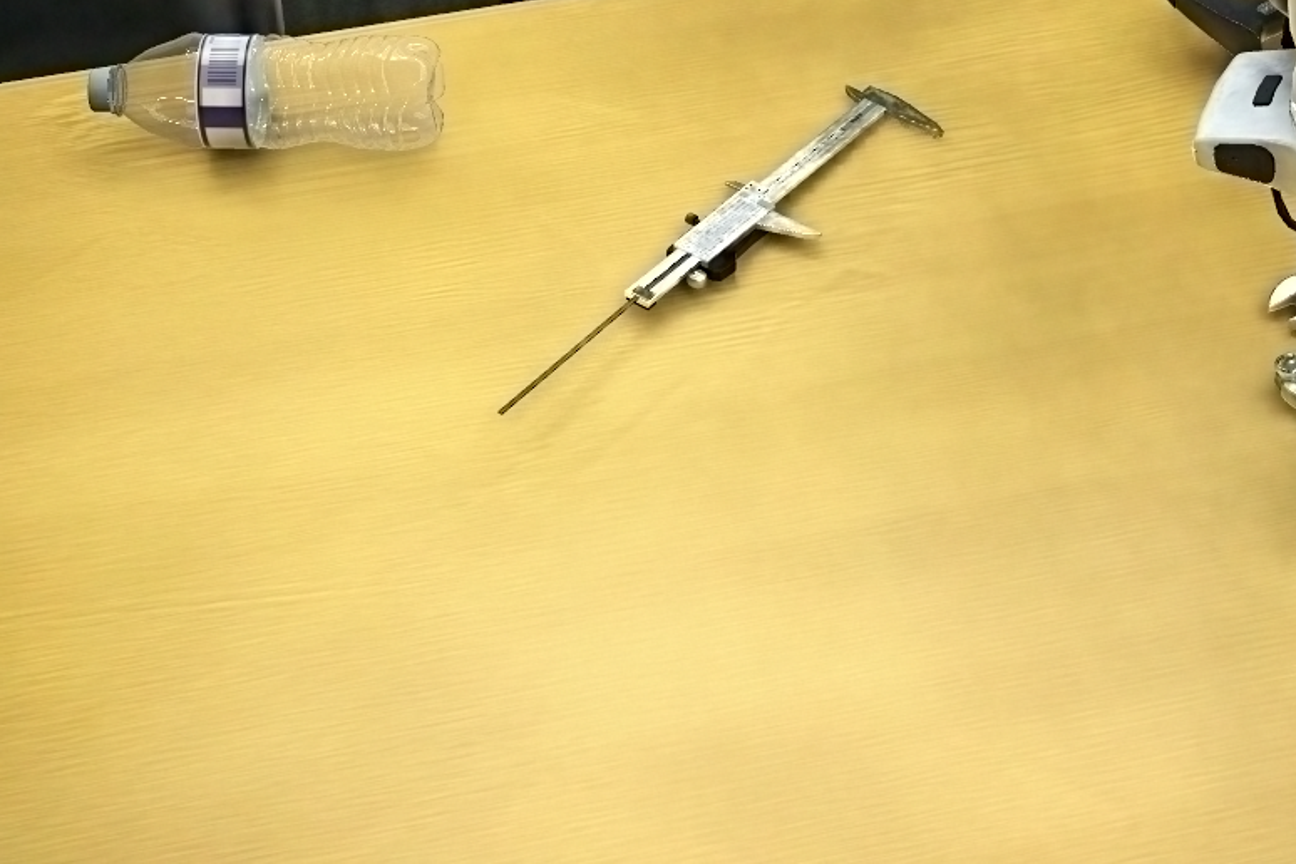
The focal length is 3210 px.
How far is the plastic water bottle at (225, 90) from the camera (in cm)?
184.4
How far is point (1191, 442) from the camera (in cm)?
168.2
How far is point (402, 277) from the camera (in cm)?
177.2
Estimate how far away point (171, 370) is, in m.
1.71
